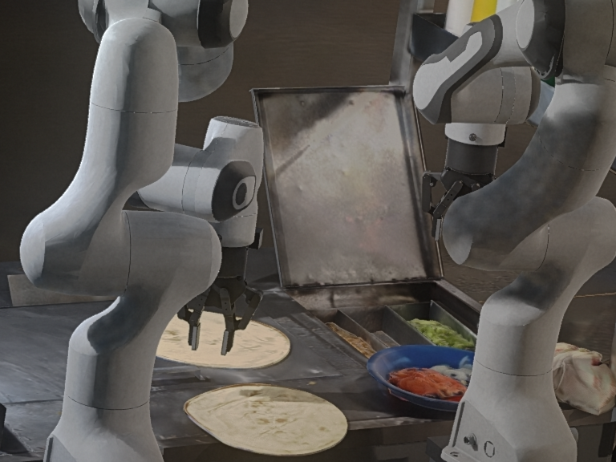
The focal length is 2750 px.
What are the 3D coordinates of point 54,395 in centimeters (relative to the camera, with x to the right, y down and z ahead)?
(-36.4, 23.6, 393.9)

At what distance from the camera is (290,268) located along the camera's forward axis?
4.505m

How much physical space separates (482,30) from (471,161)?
322 mm

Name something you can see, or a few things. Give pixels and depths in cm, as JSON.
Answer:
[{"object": "blue plate", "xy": [461, 358], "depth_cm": 421.6}]

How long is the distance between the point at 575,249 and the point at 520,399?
223mm

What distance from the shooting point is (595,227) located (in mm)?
3760

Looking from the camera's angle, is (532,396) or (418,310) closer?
(532,396)

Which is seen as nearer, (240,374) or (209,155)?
(209,155)

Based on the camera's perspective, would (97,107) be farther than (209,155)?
No

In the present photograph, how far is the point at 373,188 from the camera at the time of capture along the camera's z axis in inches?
181.71

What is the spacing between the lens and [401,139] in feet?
15.307

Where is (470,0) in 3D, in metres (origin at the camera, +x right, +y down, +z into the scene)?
(0.268, -0.381, 4.536)

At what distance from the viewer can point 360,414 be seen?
4.016 m

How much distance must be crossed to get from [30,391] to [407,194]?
94.3cm

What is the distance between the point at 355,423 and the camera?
397.8 cm

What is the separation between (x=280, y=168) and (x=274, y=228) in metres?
0.105

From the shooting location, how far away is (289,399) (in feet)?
13.198

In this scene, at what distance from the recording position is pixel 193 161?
379.1 centimetres
